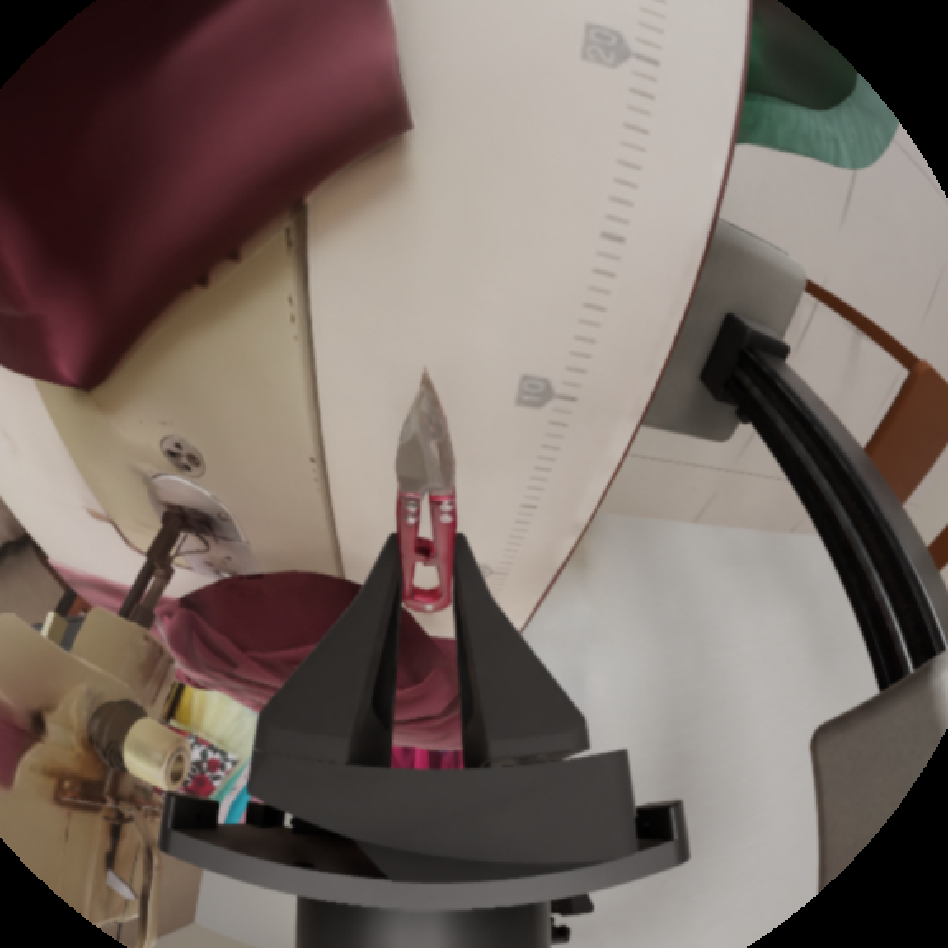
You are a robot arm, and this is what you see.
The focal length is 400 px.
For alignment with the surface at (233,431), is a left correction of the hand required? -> Yep.
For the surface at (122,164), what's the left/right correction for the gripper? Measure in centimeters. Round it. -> Left by 8 centimeters.
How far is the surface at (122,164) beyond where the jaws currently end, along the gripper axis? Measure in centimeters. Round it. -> 2 centimeters.
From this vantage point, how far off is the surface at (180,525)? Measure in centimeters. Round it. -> 18 centimeters.
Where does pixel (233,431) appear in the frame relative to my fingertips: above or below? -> Above.
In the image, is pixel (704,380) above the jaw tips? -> Yep.
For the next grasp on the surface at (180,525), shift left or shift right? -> Left.
